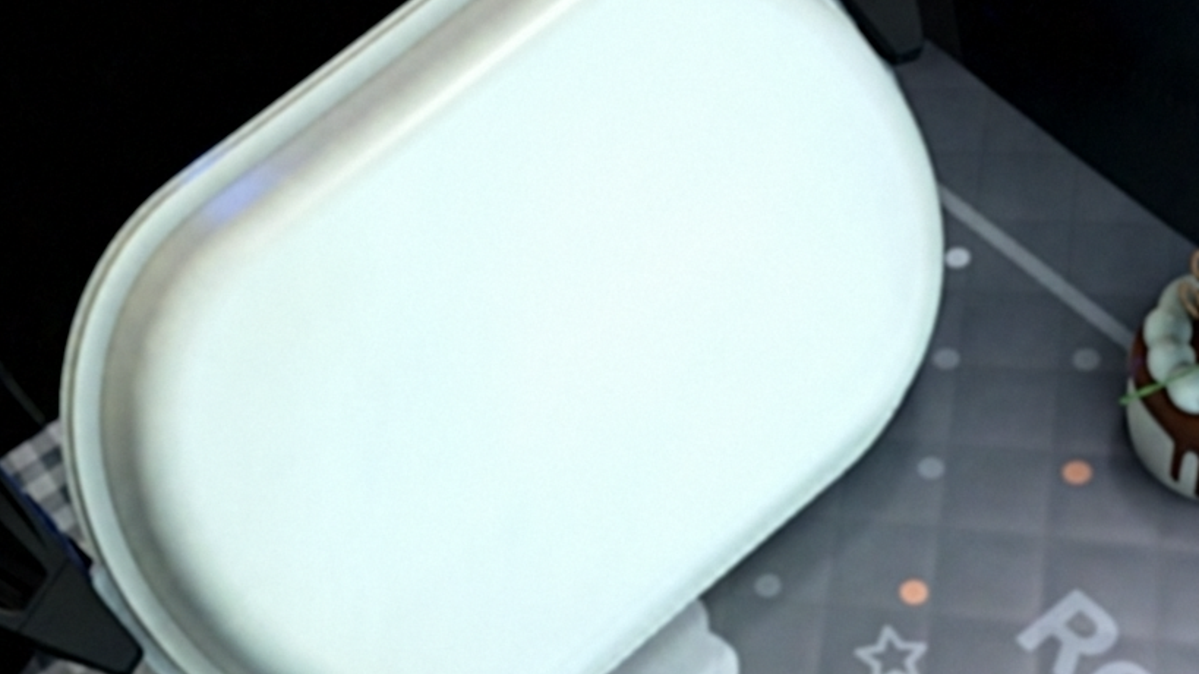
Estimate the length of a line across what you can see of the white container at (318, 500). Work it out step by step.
Real size ≈ 20.1 cm
Opposite edges: (304, 82), (693, 598)
Size in pixels = √((693 - 304)² + (598 - 82)²) = 646 px
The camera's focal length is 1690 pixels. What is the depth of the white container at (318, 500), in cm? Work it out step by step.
Distance from the camera = focal length · real size / size in pixels = 1690 · 20.1 / 646 = 52.6 cm
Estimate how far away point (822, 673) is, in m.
0.55
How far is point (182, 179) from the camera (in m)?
0.52
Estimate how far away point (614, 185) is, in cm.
50.8
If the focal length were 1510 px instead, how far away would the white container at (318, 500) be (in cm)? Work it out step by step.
Distance from the camera = focal length · real size / size in pixels = 1510 · 20.1 / 646 = 47.0 cm
